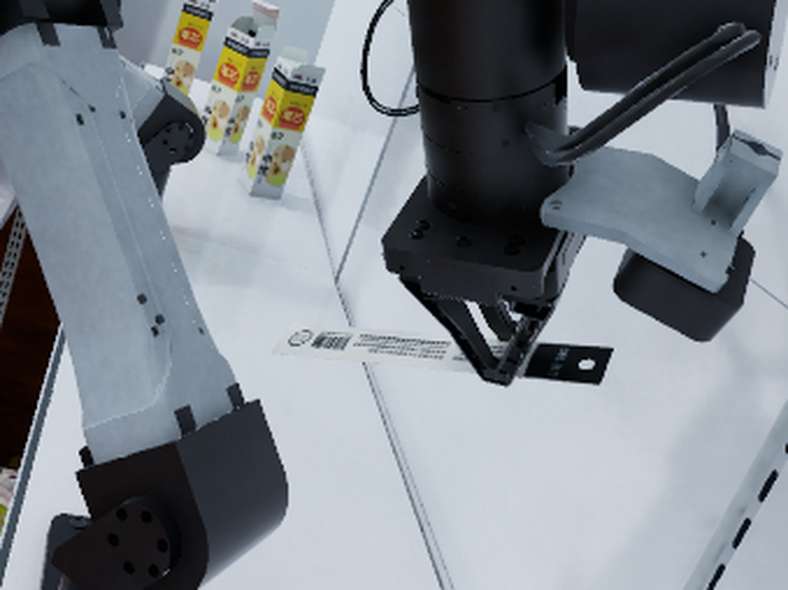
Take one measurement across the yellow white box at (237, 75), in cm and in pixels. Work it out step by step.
Real size ≈ 22.7 cm
Endpoints: (213, 155), (261, 0)
Apparent size = sqrt((261 - 213)^2 + (155 - 0)^2) = 162 px
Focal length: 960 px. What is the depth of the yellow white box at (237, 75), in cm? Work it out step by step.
Depth = focal length * real size / apparent size = 960 * 22.7 / 162 = 134.5 cm
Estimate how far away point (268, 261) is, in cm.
108.6
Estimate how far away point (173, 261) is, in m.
0.451
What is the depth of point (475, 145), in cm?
35.5
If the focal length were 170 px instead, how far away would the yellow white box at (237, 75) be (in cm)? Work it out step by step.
Depth = focal length * real size / apparent size = 170 * 22.7 / 162 = 23.8 cm
